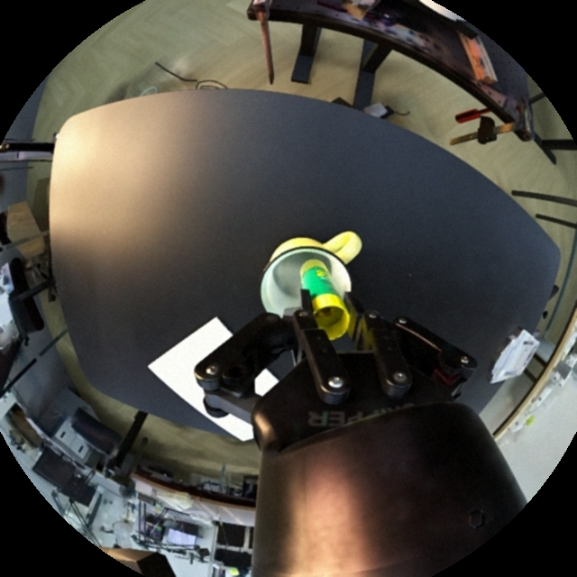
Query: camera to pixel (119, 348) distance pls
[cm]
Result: 35.9 cm
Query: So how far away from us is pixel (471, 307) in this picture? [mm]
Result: 328 mm
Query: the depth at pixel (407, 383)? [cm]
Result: 6.8 cm
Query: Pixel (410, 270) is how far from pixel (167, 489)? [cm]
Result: 120.0 cm
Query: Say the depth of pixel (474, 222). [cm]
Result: 26.8 cm
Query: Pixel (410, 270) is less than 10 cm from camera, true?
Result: no
